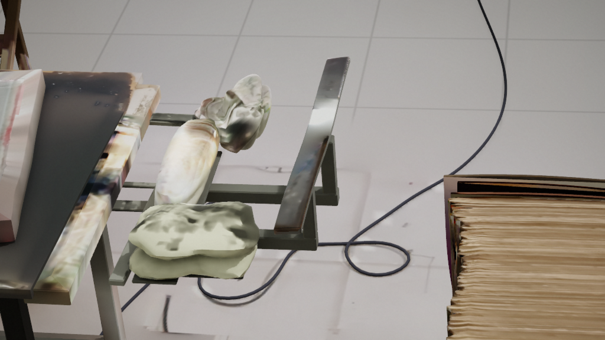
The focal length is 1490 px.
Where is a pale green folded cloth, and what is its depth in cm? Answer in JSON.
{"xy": [181, 225], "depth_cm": 230.2}
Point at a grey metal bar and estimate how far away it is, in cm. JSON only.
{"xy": [314, 153], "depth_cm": 230.8}
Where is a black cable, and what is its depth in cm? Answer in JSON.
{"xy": [380, 242], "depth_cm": 357.9}
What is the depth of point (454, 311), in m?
2.071
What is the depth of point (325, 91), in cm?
247.6
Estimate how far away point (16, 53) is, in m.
3.477
